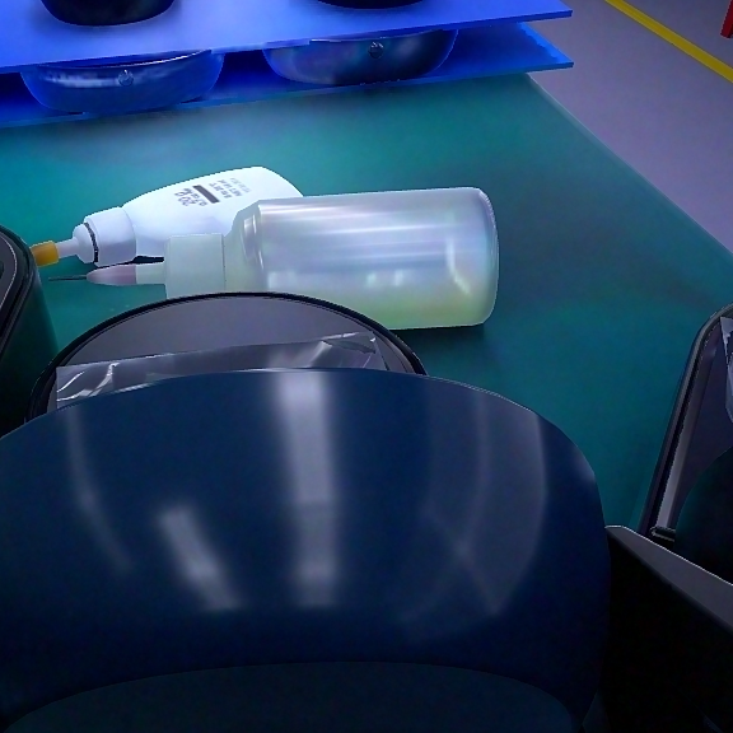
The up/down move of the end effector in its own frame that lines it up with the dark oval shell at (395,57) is 2.3 cm down.
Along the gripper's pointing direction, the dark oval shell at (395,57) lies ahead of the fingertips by 37.9 cm.
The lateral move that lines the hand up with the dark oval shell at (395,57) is 7.2 cm right.
